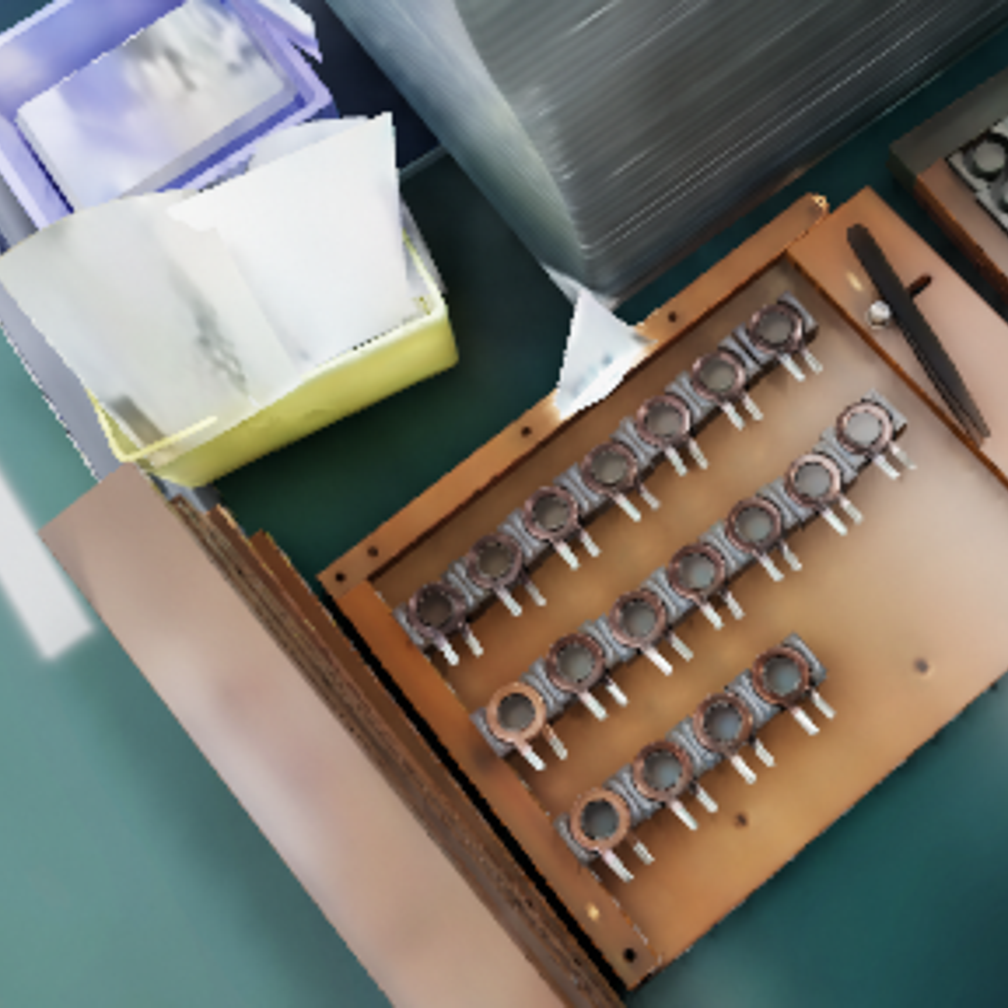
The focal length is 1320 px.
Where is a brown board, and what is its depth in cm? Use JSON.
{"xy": [152, 593], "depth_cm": 52.4}
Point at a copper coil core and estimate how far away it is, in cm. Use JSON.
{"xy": [687, 582], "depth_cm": 57.2}
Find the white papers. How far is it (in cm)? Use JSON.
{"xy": [292, 236], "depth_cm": 58.6}
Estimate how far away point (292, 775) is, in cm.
50.0
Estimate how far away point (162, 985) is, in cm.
56.3
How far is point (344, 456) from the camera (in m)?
0.628
